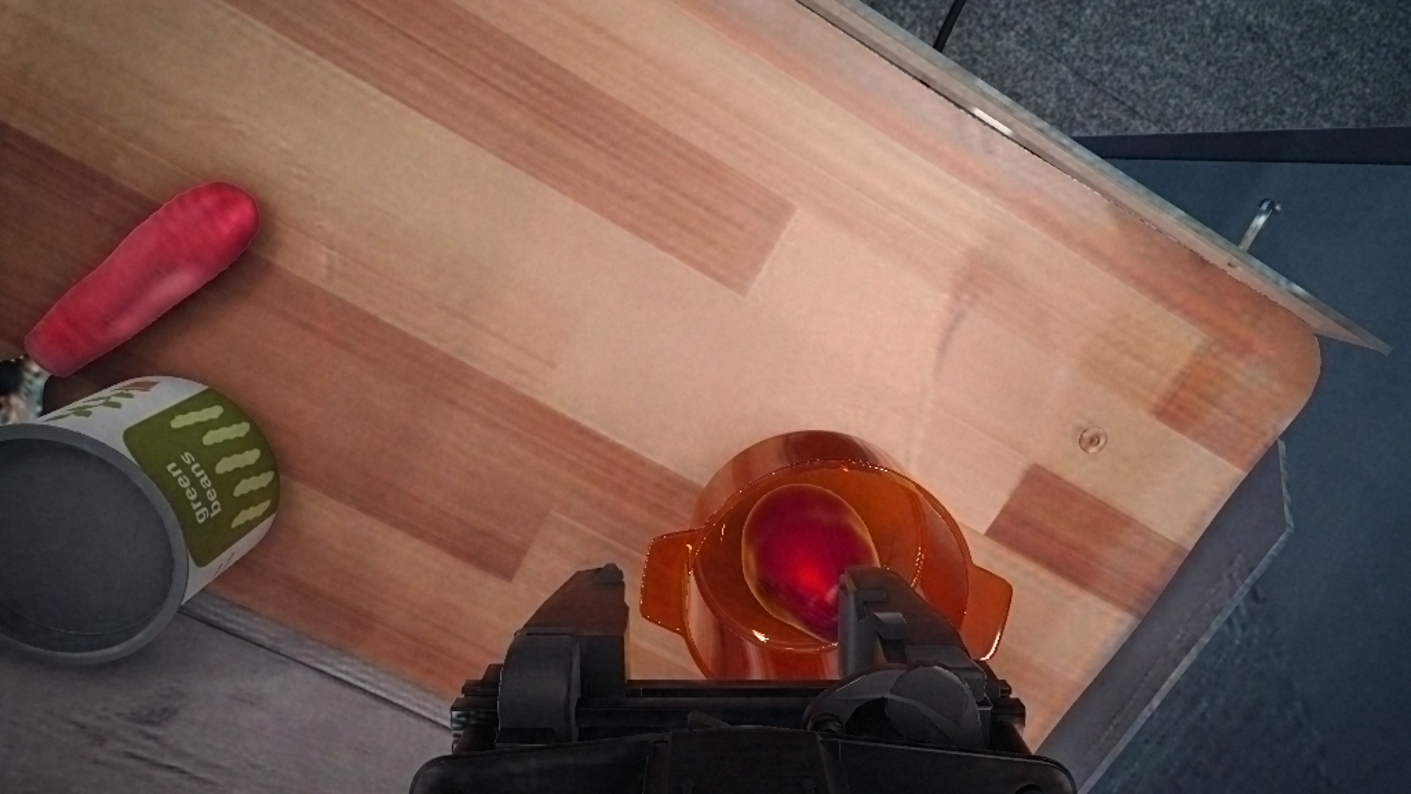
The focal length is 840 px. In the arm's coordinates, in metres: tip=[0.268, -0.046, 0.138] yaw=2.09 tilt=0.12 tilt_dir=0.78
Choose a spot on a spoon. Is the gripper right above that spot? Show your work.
Spoon: at (156, 263)
Spot straight below the gripper: (717, 487)
Gap right in the picture: about -0.153 m
Gap up in the picture: about 0.071 m
Picture right, in the arm's axes = (cos(yaw), sin(yaw)) = (cos(2.09), sin(2.09)) = (-0.496, 0.868)
Picture up, in the arm's axes = (-sin(yaw), cos(yaw)) = (-0.868, -0.496)
Move = gap right * picture right + gap up * picture up = -0.153 * (-0.496, 0.868) + 0.071 * (-0.868, -0.496) = (0.014, -0.168) m
Target = tip + move = (0.268, -0.046) + (0.014, -0.168) = (0.282, -0.214) m
Length of the move = sqrt(0.014^2 + (-0.168)^2) = 0.169 m
Lined up (within 0.02 m)? 0.169 >= 0.02, so no
